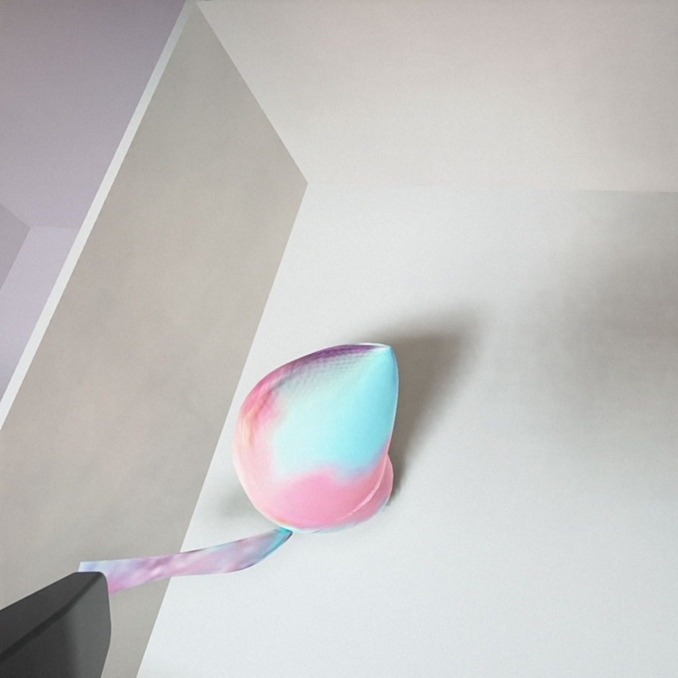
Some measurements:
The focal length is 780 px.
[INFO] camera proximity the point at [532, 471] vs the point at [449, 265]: The point at [532, 471].
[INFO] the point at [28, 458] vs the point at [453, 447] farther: The point at [453, 447].
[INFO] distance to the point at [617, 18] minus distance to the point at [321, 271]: -5.7 inches.
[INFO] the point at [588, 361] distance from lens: 15.0 inches.
